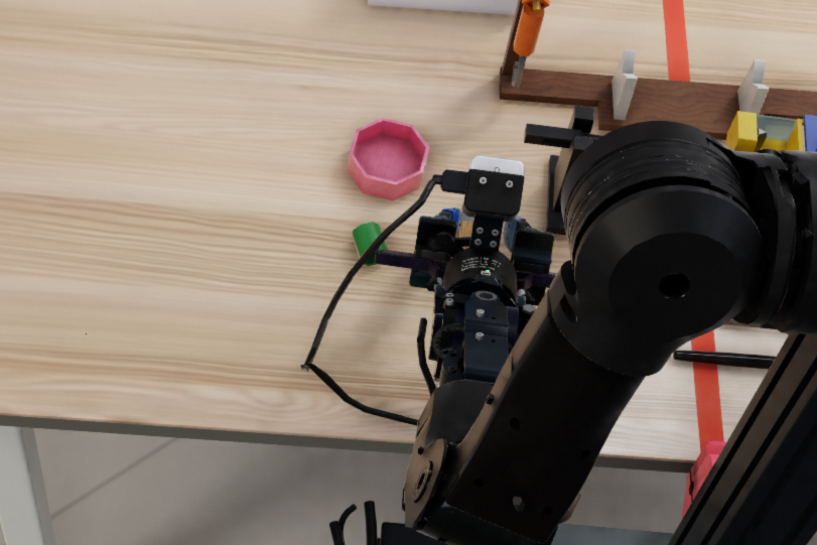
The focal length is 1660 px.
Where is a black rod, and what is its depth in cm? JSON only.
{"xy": [709, 359], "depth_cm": 136.3}
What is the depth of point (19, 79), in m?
1.491
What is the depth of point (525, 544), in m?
0.976
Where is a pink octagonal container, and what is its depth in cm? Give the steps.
Location: (377, 163)
Edge pixels: (377, 197), (397, 120)
Size in pixels = sqrt((397 - 377)^2 + (197 - 120)^2) = 80 px
True size: about 7.1 cm
Distance = focal length * true size / size in pixels = 1660 * 7.1 / 80 = 147.3 cm
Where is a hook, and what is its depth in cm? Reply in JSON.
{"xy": [531, 18], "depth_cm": 139.9}
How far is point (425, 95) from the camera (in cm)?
150.8
